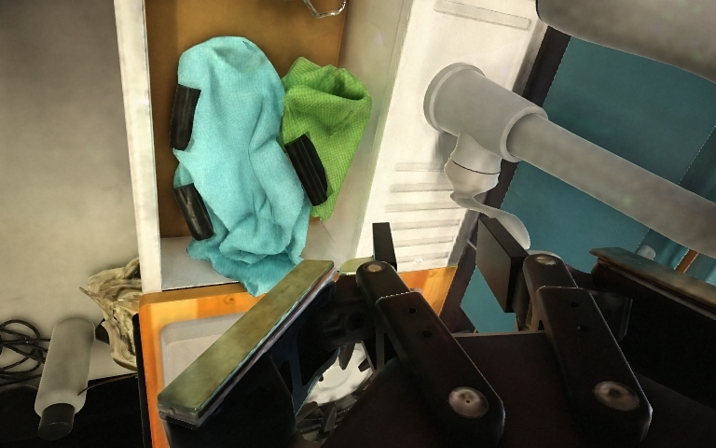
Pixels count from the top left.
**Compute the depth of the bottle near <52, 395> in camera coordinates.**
The bottle near <52, 395> sits about 734 millimetres away.

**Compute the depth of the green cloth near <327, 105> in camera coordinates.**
The green cloth near <327, 105> sits about 262 millimetres away.

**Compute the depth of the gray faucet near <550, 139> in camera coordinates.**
The gray faucet near <550, 139> sits about 211 millimetres away.

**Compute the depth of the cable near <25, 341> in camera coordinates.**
The cable near <25, 341> sits about 860 millimetres away.

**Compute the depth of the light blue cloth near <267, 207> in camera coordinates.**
The light blue cloth near <267, 207> sits about 309 millimetres away.

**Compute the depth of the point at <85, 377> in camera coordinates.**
The point at <85, 377> sits about 799 millimetres away.

